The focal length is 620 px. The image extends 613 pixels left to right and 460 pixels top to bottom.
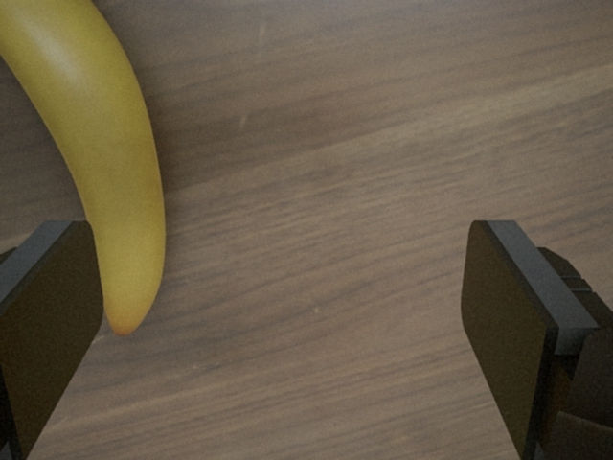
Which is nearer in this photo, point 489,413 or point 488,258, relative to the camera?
point 488,258

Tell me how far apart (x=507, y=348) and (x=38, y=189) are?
0.762ft

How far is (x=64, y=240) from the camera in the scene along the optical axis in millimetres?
100

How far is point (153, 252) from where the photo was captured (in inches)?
10.00

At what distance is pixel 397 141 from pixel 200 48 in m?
0.090

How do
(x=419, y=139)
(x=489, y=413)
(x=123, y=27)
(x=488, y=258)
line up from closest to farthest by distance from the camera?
(x=488, y=258), (x=123, y=27), (x=419, y=139), (x=489, y=413)

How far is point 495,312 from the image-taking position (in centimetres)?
9.7

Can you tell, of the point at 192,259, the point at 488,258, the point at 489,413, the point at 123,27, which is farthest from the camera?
the point at 489,413

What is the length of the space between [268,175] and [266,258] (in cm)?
4.1

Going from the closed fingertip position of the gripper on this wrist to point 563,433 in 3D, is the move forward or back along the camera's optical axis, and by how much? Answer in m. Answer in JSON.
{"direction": "back", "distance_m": 0.064}

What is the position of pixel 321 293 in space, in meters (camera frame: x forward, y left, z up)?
(0.298, -0.007, -0.031)

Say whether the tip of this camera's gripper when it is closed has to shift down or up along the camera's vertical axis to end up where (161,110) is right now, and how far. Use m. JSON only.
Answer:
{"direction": "up", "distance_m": 0.056}

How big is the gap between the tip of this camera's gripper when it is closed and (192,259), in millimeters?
178

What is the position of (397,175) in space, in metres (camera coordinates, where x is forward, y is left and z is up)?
(0.272, -0.040, 0.024)

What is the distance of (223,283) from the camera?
29.3 centimetres

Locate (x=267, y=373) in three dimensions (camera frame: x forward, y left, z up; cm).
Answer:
(31.8, 2.0, -7.4)

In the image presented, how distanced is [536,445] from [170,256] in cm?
22.3

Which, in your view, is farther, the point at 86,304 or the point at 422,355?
the point at 422,355

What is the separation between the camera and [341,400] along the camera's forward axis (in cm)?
32.8

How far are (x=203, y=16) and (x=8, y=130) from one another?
0.095m

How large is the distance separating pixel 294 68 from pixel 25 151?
0.390ft

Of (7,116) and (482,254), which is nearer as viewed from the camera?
(482,254)

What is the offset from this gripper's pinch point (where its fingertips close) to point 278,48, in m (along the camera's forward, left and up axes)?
(0.130, 0.007, 0.079)

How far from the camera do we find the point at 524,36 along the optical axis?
24.7 centimetres

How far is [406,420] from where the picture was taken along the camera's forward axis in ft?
1.101

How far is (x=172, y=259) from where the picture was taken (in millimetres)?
286

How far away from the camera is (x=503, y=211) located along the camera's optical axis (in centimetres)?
28.1
